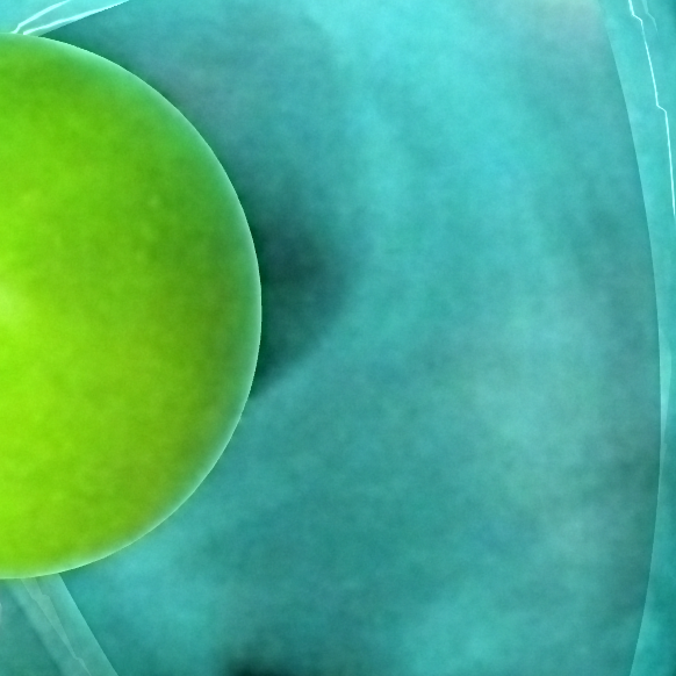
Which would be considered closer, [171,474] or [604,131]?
[171,474]

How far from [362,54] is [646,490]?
7.6cm

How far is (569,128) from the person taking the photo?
0.257 feet

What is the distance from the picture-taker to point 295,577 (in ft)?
0.34

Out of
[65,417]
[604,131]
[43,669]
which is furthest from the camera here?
[43,669]

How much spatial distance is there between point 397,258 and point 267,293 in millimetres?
17

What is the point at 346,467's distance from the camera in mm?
97

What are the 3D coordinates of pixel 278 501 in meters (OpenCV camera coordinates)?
(-0.009, 0.024, 0.099)

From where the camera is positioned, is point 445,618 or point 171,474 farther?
point 445,618

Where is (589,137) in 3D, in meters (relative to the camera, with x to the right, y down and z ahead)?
(0.032, -0.024, 0.079)

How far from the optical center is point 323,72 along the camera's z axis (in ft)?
0.25

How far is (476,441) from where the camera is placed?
0.311 feet

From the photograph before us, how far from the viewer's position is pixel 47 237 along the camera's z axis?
0.04 m

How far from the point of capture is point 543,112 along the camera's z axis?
0.254 feet

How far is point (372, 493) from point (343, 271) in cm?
3.4

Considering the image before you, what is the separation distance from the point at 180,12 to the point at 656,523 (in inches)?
4.03

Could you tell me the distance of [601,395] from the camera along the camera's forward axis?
92 millimetres
